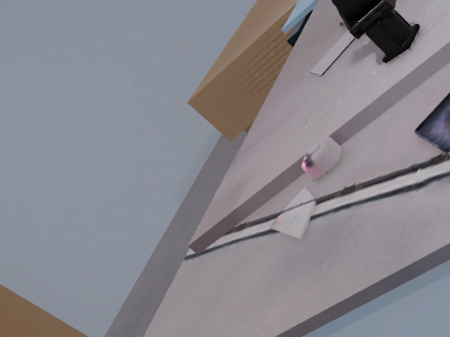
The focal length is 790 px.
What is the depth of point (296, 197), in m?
1.269
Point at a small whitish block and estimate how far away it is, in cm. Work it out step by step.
Location: (328, 157)
Edges: (306, 173), (336, 142)
Apparent size = √((336 − 306)² + (173 − 142)²) = 43 px
Actual size ≈ 6.9 cm
Distance from the camera = focal length × actual size ÷ apparent size = 790 × 6.9 ÷ 43 = 126.8 cm
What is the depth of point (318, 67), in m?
1.713
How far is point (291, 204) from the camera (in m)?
1.266
